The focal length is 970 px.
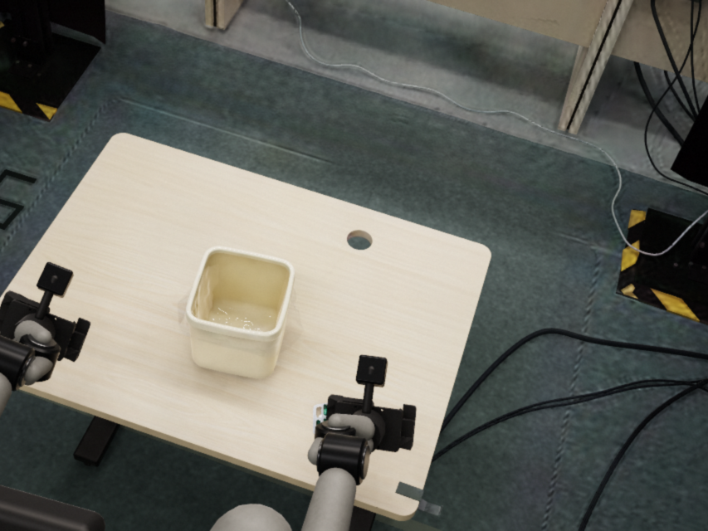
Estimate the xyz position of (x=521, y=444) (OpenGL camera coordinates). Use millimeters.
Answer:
(404, -431, -2348)

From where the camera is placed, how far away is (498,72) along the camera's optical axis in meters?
3.196

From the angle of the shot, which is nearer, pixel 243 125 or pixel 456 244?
pixel 456 244

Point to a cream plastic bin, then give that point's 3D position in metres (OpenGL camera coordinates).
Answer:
[221, 360], at (-0.223, -0.160, -1.633)

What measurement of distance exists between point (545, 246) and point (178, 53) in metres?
1.296

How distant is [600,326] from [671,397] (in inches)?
10.25

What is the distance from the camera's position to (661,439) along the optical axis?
240.1 cm

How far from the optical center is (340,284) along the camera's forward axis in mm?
1810

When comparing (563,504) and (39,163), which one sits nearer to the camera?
(563,504)

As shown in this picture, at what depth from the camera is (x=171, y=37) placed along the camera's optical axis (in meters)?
3.114

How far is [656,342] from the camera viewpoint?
2.584 m

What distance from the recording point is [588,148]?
3.023m

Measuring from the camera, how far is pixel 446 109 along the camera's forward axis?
3.057 metres

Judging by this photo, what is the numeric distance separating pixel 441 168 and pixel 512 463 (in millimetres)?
958

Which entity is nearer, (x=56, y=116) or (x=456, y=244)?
(x=456, y=244)

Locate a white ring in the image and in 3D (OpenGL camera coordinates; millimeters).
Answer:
(189, 306), at (-264, -66, -1561)

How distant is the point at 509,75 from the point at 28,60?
1516mm

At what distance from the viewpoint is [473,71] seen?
3185 millimetres

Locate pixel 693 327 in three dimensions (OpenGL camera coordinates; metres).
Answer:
(0.915, -0.167, -2.629)
